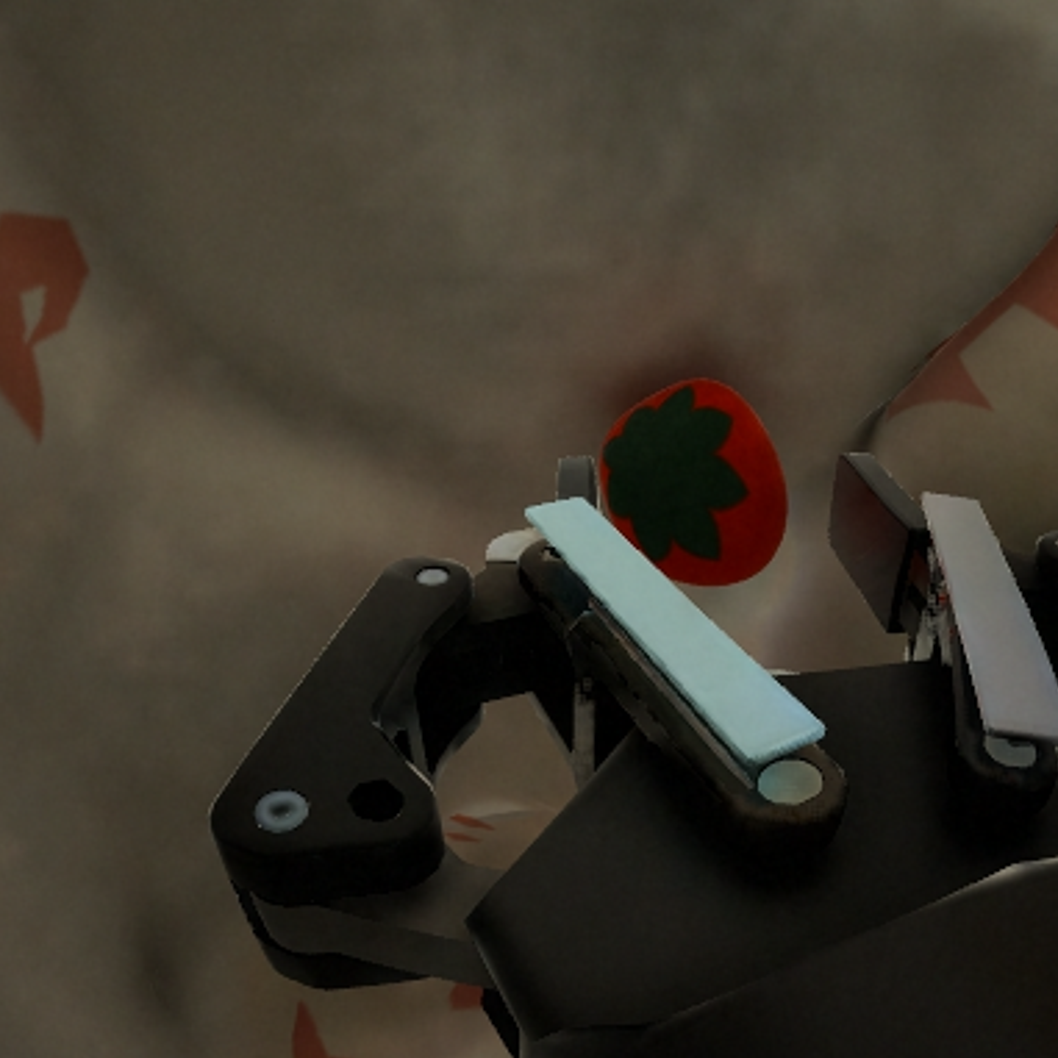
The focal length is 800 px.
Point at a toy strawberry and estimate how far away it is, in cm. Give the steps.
Location: (665, 501)
Opposite edges: (649, 397), (741, 580)
Apparent span = sqrt((741 - 649)^2 + (580 - 397)^2) = 205 px
Physical span: about 4.5 cm
Depth = focal length * physical span / apparent span = 800 * 4.5 / 205 = 17.6 cm
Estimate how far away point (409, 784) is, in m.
0.075
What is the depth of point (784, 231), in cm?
15.4
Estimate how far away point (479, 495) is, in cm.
20.9
